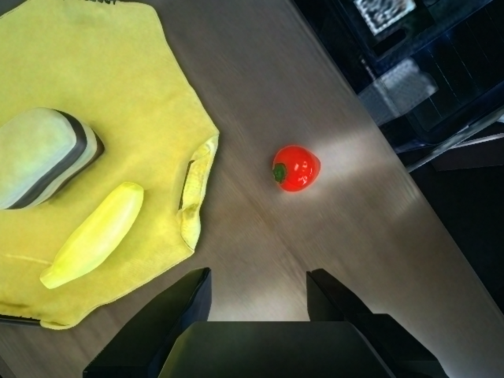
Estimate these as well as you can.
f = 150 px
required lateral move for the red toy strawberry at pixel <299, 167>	Right.
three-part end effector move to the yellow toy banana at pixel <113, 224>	Left by 11.7 cm, up by 2.5 cm and forward by 3.6 cm.
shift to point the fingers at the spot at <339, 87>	Right by 9.0 cm and up by 16.1 cm.
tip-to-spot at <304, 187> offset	Right by 4.0 cm, up by 5.6 cm and forward by 3.7 cm.
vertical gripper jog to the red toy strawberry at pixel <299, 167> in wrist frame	Up by 7.1 cm.
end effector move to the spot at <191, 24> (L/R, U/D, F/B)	Left by 6.5 cm, up by 22.3 cm and forward by 6.9 cm.
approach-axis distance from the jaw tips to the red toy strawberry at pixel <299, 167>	2.8 cm.
